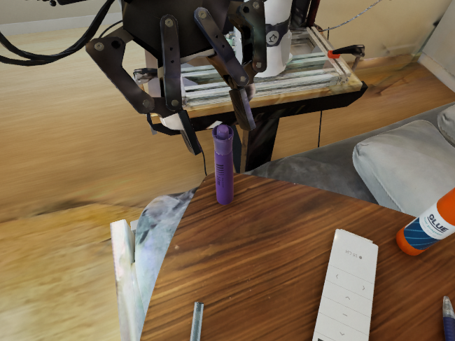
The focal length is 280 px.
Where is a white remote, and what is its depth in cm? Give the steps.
Pixel: (352, 292)
Edges: (318, 312), (370, 318)
Span in the image = √((370 - 318)² + (318 - 312)²) = 52 px
Physical span ≈ 4.6 cm
Distance from the camera = focal length · physical span / span in the image = 280 · 4.6 / 52 = 24.8 cm
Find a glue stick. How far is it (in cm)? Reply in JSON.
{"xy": [421, 239], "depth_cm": 26.9}
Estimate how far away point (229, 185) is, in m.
0.286
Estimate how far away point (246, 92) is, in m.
0.238
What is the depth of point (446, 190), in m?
0.673
